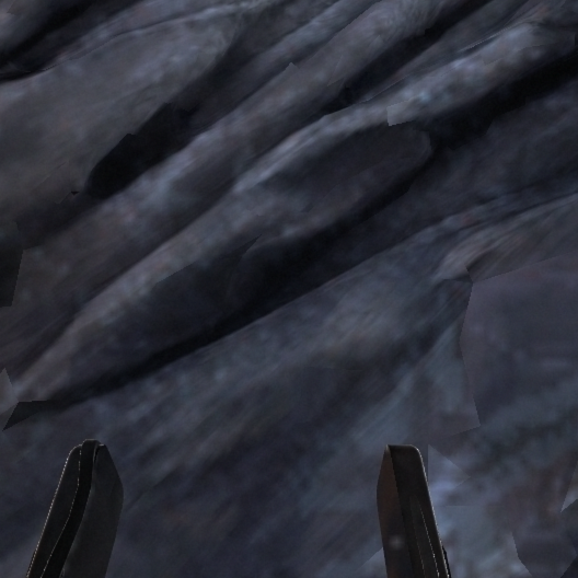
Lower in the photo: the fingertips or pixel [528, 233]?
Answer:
the fingertips
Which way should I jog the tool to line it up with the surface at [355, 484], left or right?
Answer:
right
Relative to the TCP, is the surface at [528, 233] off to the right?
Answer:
yes
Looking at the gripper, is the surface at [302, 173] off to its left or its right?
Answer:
right
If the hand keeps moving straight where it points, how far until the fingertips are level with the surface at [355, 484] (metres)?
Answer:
about 0.040 metres
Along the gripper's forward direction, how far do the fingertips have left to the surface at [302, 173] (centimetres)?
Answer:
about 14.2 centimetres
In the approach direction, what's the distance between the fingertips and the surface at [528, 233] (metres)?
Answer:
about 0.101 metres
